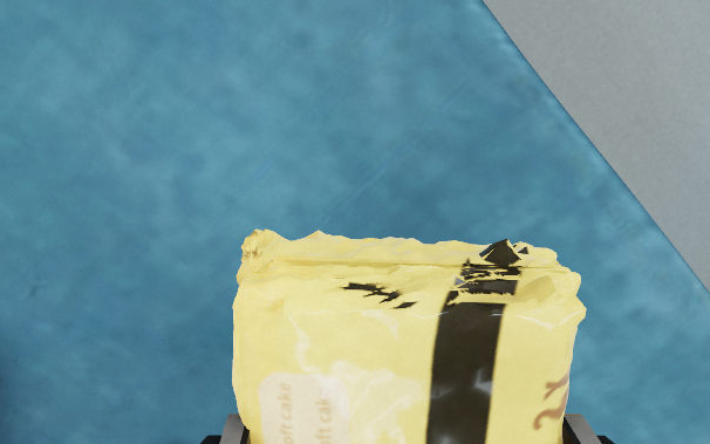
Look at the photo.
Let me know the depth of point (454, 408). Use m.
Answer:
Approximately 0.115 metres.
From where this photo was taken, how far away is point (404, 349) (m)?
Answer:
Approximately 0.109 metres.
If I'm looking through this camera, how far away is point (362, 393) (m)?
Answer:
Approximately 0.112 metres.
How far is point (465, 333) from where the picture was taken (m)?
Answer:
Approximately 0.109 metres.
Guess how far point (315, 390) is from the lens. Use m.
Answer:
Approximately 0.113 metres.
Please verify whether the lens is less than 0.2 metres from point (411, 323). (yes/no)
Answer:
Yes.
How far does point (514, 425) lie from the point of view of this shot (m)?
Answer:
Approximately 0.116 metres.
